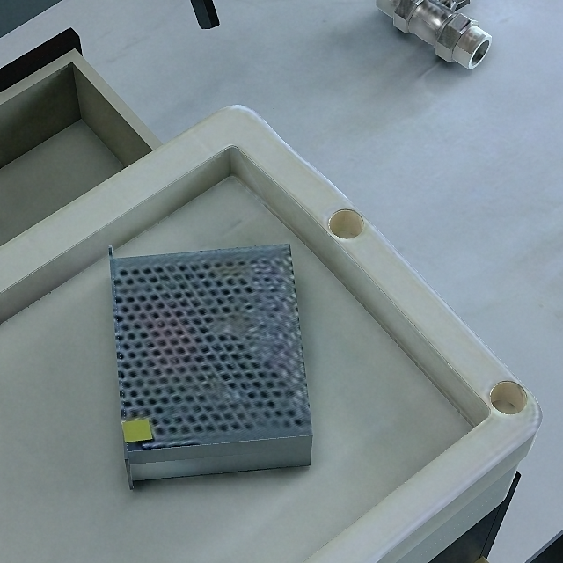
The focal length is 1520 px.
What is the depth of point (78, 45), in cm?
101.5
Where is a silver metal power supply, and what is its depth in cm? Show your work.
Pixel: (230, 409)
Edge pixels: (203, 250), (220, 474)
Apparent size = √((220 - 203)² + (474 - 250)²) = 225 px
Physical size ≈ 11.3 cm
Depth = focal length · physical size / apparent size = 1520 · 11.3 / 225 = 76.3 cm
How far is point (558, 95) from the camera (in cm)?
123.7
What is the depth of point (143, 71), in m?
1.24
